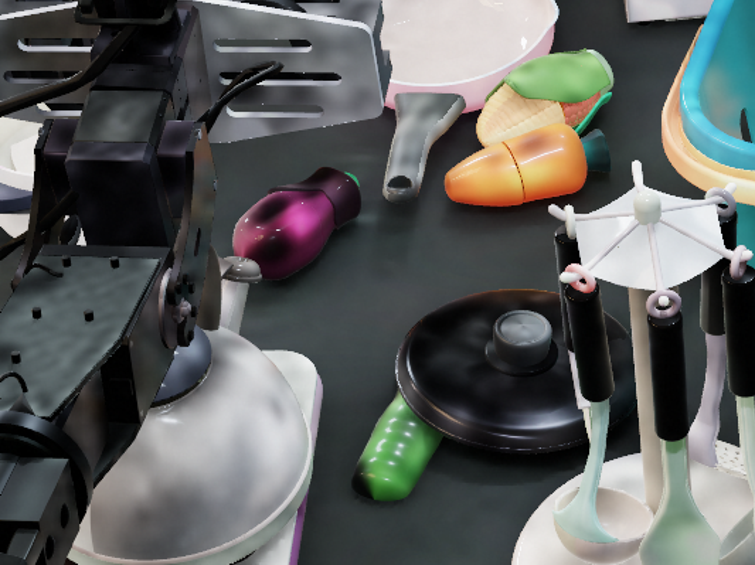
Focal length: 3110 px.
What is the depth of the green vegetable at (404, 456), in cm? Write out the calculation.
Actual size ≈ 2.8 cm
Edges: (371, 437), (424, 468)
Apparent size = sqrt((424 - 371)^2 + (468 - 437)^2) = 61 px
Depth = focal length * actual size / apparent size = 3110 * 2.8 / 61 = 142.8 cm
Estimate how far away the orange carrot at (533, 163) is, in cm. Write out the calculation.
Actual size ≈ 8.1 cm
Edges: (445, 183), (608, 148)
Apparent size = sqrt((608 - 445)^2 + (183 - 148)^2) = 167 px
Depth = focal length * actual size / apparent size = 3110 * 8.1 / 167 = 150.8 cm
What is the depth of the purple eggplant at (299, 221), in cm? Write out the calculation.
Actual size ≈ 3.8 cm
Edges: (269, 190), (323, 246)
Apparent size = sqrt((323 - 269)^2 + (246 - 190)^2) = 78 px
Depth = focal length * actual size / apparent size = 3110 * 3.8 / 78 = 151.5 cm
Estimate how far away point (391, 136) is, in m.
1.568
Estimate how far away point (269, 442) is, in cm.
130.1
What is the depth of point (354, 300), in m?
1.477
